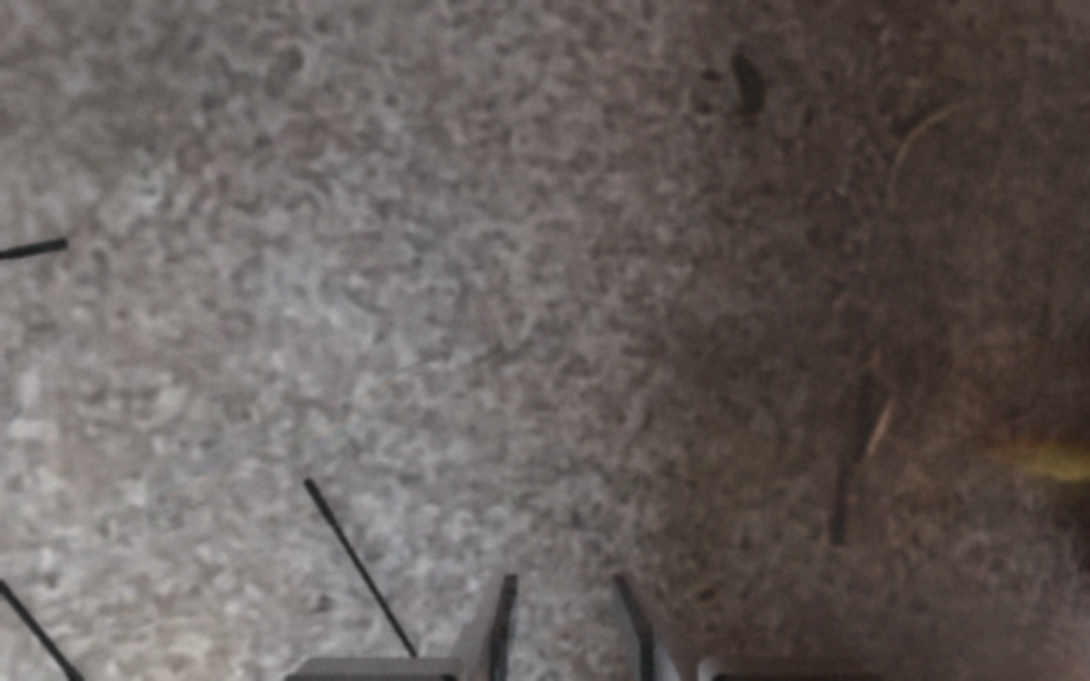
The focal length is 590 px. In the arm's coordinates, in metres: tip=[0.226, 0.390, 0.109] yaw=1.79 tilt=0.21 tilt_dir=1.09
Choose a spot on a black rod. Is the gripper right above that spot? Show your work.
Black rod: at (311, 490)
Spot straight below the gripper: (531, 517)
Error right in the picture ≈ -0.090 m
Error up in the picture ≈ 0.016 m
Picture right, in the arm's axes = (cos(yaw), sin(yaw)) = (cos(1.79), sin(1.79)) = (-0.217, 0.976)
Picture up, in the arm's axes = (-sin(yaw), cos(yaw)) = (-0.976, -0.217)
Move = error right × picture right + error up × picture up = -0.090 × (-0.217, 0.976) + 0.016 × (-0.976, -0.217) = (0.004, -0.091) m
New position = tip + move = (0.226, 0.390) + (0.004, -0.091) = (0.230, 0.299) m
Distance to move = √(0.004² + (-0.091)²) = 0.091 m
Lined up (within 0.02 m)? 0.091 ≥ 0.02, so no
